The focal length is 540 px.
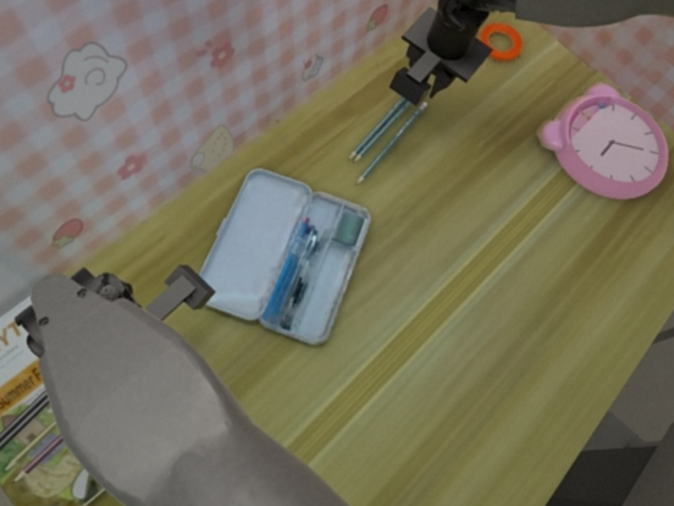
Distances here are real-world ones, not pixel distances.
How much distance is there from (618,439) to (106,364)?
1.184 metres

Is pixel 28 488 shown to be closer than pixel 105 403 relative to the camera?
No

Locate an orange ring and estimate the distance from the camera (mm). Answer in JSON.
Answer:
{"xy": [506, 56], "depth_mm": 885}

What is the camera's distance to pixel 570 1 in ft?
1.792

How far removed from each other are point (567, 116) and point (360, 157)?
334 mm

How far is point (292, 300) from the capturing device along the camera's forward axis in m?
0.696

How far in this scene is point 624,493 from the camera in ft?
2.426

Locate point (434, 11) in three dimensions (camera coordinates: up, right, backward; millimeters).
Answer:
(317, 128, -715)

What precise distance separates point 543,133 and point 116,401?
72.4 centimetres

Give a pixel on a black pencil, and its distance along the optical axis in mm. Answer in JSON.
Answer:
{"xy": [44, 402], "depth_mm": 615}

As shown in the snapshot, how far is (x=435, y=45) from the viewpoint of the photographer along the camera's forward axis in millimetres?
680

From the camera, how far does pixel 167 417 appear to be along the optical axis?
0.319 metres

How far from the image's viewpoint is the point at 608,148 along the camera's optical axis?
32.88 inches

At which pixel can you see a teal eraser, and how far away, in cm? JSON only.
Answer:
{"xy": [355, 226], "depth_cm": 73.6}

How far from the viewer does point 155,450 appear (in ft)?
1.016

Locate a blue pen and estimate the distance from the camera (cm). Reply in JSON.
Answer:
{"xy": [286, 269], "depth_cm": 70.7}

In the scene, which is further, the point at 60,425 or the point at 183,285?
the point at 183,285

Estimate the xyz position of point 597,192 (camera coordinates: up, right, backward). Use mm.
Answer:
(91, 394, -811)

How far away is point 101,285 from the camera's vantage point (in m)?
0.398

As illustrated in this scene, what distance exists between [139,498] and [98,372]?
3.27 inches

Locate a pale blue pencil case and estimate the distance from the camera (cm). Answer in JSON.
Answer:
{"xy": [242, 280], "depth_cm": 70.1}

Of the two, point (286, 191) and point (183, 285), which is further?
point (286, 191)
